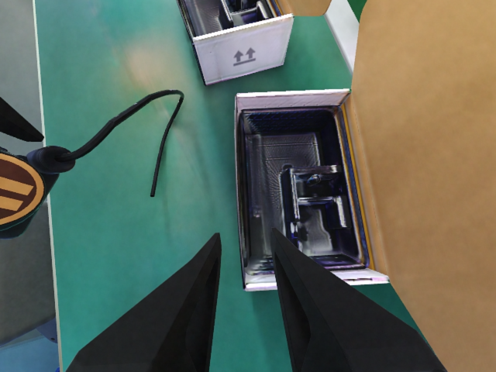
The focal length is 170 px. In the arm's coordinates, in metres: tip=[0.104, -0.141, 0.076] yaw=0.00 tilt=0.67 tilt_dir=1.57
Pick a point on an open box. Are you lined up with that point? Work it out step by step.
Open box: at (251, 43)
Where the gripper would land, going straight down: (245, 232)
Offset right in the picture: about 0.015 m
Offset up in the picture: about 0.211 m
Picture right, in the arm's axes = (cos(yaw), sin(yaw)) = (cos(0.00), sin(0.00)) = (1.000, 0.000)
Picture up, in the arm's axes = (-sin(yaw), cos(yaw)) = (0.000, 1.000)
Move = offset right * picture right + offset up * picture up = 0.015 * (1.000, 0.000) + 0.211 * (0.000, 1.000) = (0.015, 0.211) m
Goal = tip + move = (0.104, -0.141) + (0.015, 0.211) = (0.119, 0.070) m
Distance to move = sqrt(0.015^2 + 0.211^2) = 0.212 m
Lined up (within 0.02 m)? 0.212 >= 0.02, so no
